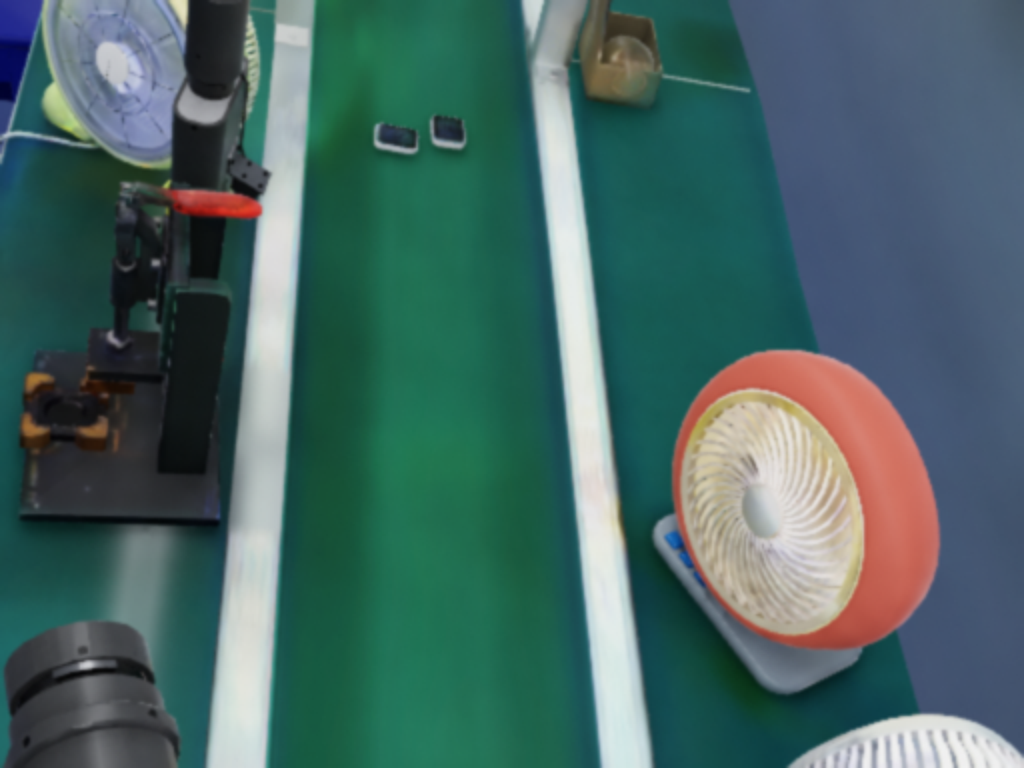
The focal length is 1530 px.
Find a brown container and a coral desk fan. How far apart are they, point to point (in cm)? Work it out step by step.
Brown container: pixel (631, 43), depth ≈ 180.3 cm
Coral desk fan: pixel (853, 511), depth ≈ 115.6 cm
Offset in the image plane ≈ 51.2 cm
Depth offset = 180.3 - 115.6 = 64.7 cm
Total distance = √(offset in the image plane² + depth offset²) = √(51.2² + 64.7²) = 82.5 cm
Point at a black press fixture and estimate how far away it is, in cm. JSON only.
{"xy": [121, 407], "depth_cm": 131.7}
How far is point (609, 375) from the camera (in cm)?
150.5
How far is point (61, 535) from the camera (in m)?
1.23
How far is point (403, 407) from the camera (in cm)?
141.5
